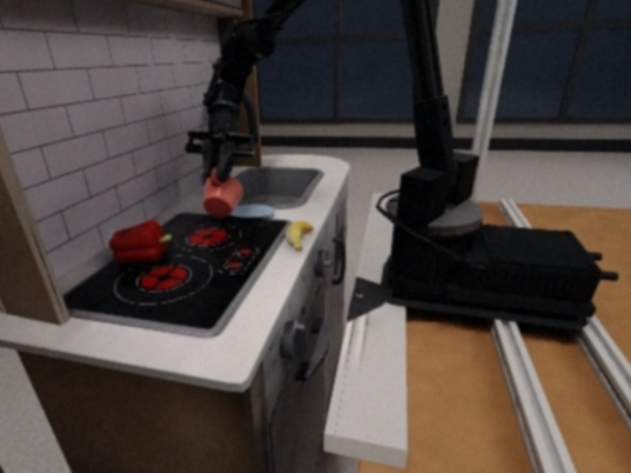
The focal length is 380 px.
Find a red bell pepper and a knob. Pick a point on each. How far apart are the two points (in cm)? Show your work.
Red bell pepper: pixel (121, 244), depth ≈ 45.7 cm
Knob: pixel (291, 330), depth ≈ 39.2 cm
Gap in the image plane ≈ 21.8 cm
Depth gap = 45.7 − 39.2 = 6.5 cm
Straight-line distance = √(gap in the image plane² + depth gap²) = √(21.8² + 6.5²) = 22.7 cm
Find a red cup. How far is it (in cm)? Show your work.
Position in the image: (215, 193)
Edge pixels: (210, 214), (230, 176)
Size in the image = √((230 − 210)² + (214 − 176)²) = 43 px
True size ≈ 6.2 cm
Distance = focal length × true size / size in the image = 380 × 6.2 / 43 = 54.8 cm
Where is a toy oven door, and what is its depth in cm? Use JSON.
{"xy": [299, 414], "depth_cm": 52.2}
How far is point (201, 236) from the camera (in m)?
0.539
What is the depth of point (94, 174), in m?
0.495
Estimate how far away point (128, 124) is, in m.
0.549
